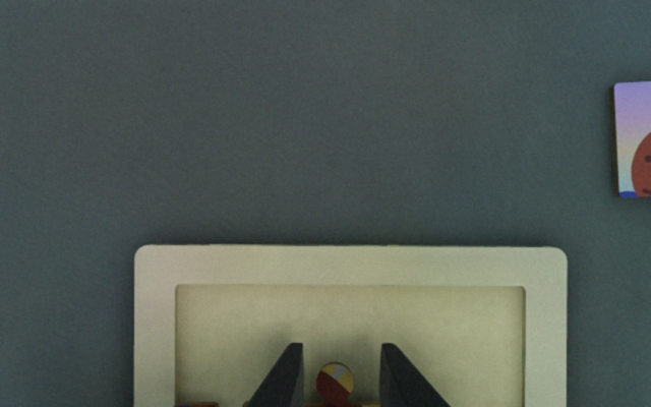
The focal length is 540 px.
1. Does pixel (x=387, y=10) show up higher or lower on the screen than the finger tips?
higher
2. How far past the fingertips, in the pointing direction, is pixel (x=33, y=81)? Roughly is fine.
0.05 meters
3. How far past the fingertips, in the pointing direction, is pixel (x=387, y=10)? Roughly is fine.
0.05 meters
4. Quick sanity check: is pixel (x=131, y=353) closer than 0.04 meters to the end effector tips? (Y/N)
N
